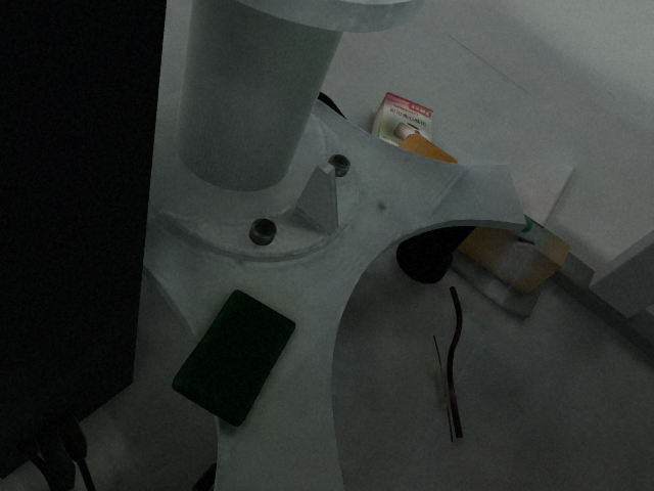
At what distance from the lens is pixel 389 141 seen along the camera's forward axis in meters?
0.868

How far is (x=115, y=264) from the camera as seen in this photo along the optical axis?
344 millimetres

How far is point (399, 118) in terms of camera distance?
0.915 metres

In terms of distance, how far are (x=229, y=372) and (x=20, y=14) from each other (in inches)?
10.88

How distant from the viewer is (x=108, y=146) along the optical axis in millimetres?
253

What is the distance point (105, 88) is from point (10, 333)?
0.176 meters

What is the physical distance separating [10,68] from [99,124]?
0.180 ft

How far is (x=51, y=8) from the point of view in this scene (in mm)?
179

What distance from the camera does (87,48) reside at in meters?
0.202

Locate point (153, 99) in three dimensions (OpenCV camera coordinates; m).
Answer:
(-0.086, -0.072, 0.253)

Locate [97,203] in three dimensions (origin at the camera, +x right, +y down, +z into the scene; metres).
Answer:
(-0.126, -0.023, 0.279)

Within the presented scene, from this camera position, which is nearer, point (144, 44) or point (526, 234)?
point (144, 44)

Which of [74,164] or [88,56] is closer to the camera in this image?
[88,56]

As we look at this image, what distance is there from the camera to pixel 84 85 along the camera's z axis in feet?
0.703

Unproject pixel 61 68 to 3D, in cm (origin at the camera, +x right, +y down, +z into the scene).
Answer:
(-10.4, -6.9, 20.0)

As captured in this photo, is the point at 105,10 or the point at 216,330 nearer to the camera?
the point at 105,10

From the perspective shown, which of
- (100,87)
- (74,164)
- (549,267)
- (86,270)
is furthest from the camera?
(549,267)

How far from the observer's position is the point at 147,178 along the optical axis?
11.76 inches

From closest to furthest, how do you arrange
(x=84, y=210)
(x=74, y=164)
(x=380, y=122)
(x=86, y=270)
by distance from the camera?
(x=74, y=164), (x=84, y=210), (x=86, y=270), (x=380, y=122)

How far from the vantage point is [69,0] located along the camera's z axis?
0.182 metres

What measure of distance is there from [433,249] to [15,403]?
51.8cm

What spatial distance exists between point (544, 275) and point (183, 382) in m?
0.603

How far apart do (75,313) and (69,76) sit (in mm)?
197
